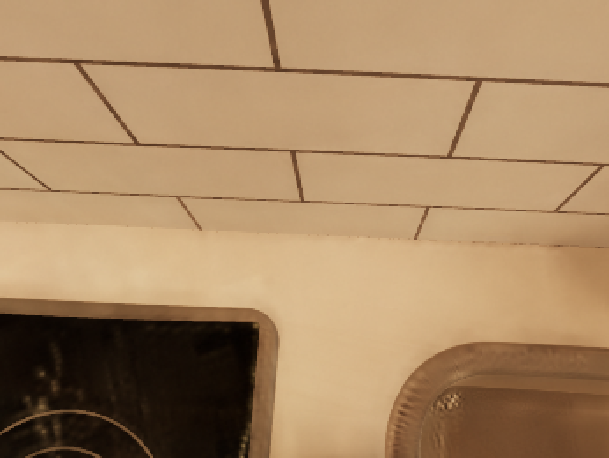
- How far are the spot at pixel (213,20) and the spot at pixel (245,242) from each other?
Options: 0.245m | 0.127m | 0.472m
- 0.127m
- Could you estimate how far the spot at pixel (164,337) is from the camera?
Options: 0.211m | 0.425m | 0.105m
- 0.211m
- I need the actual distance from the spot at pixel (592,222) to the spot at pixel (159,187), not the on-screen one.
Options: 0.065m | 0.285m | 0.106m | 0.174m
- 0.174m
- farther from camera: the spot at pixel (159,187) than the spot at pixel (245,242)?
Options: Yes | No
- No
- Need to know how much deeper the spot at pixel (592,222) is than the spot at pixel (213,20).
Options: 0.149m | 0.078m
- 0.078m
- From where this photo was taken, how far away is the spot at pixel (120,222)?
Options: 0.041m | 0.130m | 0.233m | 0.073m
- 0.233m
